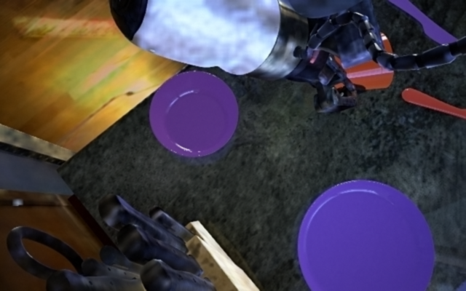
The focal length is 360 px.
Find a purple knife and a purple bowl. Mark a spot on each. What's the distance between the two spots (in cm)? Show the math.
Purple knife: at (432, 29), depth ≈ 55.9 cm
Purple bowl: at (190, 110), depth ≈ 53.0 cm
Offset in the image plane ≈ 39.5 cm
Depth offset = 55.9 - 53.0 = 2.9 cm
Distance = sqrt(offset in the image plane^2 + depth offset^2) = sqrt(39.5^2 + 2.9^2) = 39.6 cm
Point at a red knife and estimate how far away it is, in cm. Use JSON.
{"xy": [416, 97], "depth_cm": 53.7}
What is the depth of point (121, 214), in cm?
21.4
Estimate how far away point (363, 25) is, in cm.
26.5
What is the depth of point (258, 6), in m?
0.304
